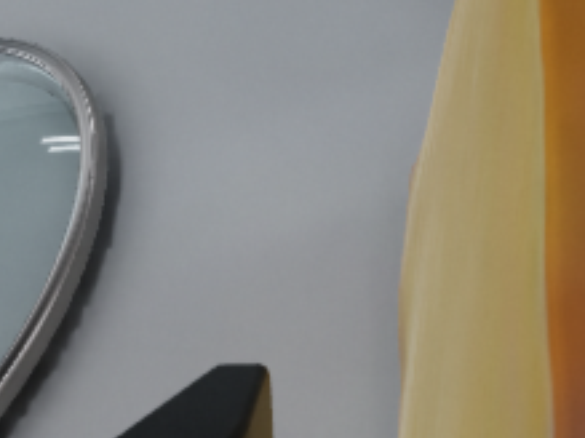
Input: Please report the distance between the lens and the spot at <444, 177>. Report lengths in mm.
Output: 201 millimetres.
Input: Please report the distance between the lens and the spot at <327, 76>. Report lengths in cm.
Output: 31.5 centimetres.
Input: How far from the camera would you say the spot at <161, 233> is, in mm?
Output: 314 millimetres.
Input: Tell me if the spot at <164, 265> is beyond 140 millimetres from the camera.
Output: Yes.
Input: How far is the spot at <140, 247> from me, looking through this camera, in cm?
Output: 31.5 centimetres.
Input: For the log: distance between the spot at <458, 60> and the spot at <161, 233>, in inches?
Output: 5.0 inches.
